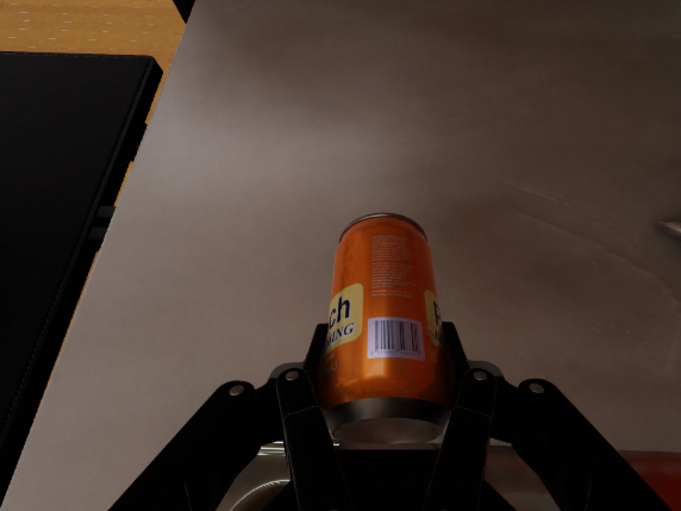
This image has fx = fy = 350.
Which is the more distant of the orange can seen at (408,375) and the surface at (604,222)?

the surface at (604,222)

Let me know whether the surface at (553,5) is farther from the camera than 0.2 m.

yes

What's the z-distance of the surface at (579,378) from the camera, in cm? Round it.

roughly 24 cm

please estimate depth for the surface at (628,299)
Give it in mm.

roughly 256 mm

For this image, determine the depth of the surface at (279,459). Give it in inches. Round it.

roughly 10 in

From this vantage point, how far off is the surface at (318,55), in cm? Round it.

roughly 38 cm

